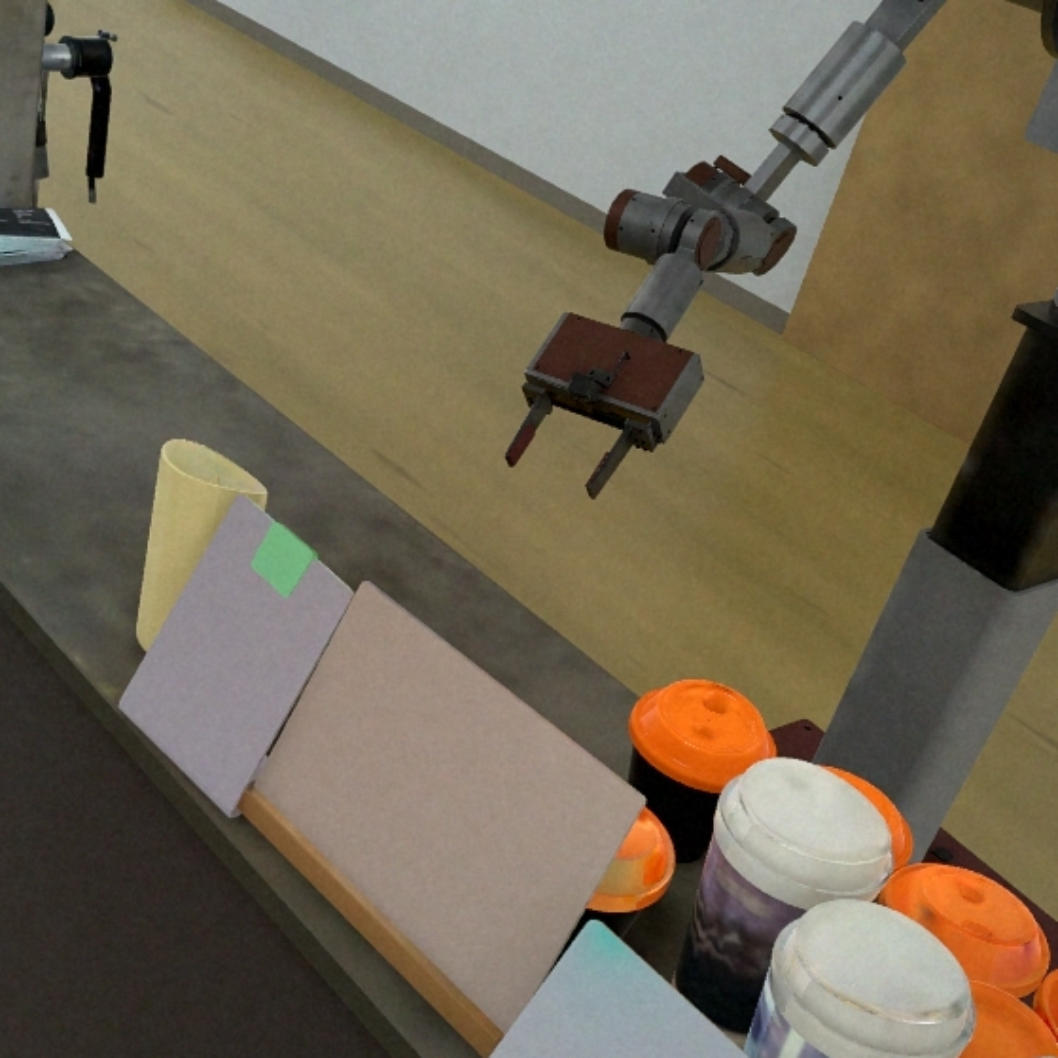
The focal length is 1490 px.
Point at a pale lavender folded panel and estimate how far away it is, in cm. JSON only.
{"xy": [207, 710], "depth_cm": 90.6}
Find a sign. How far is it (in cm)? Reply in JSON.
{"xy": [407, 786], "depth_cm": 81.9}
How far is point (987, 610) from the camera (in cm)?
171.8
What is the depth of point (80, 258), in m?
1.545
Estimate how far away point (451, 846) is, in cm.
79.8
